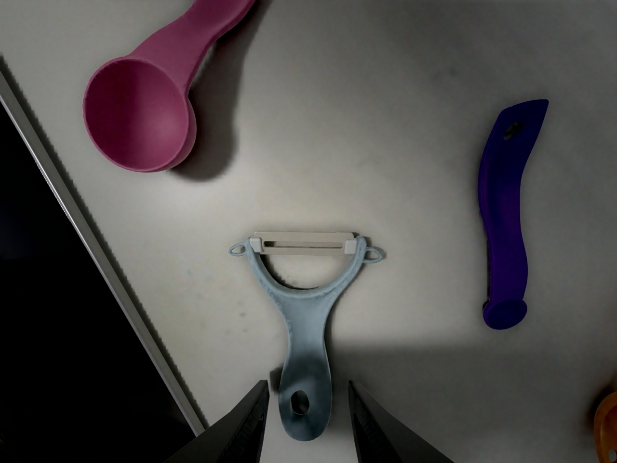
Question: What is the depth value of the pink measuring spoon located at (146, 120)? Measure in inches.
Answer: Approximately 3.5 in

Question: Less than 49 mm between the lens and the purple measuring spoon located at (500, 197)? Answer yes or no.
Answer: No

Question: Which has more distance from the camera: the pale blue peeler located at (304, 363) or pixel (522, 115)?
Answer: The pale blue peeler located at (304, 363)

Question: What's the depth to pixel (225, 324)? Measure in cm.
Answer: Approximately 11.0 cm

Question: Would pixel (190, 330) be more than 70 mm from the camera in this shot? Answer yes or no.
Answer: Yes

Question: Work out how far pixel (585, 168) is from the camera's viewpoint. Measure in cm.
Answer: Approximately 9.0 cm

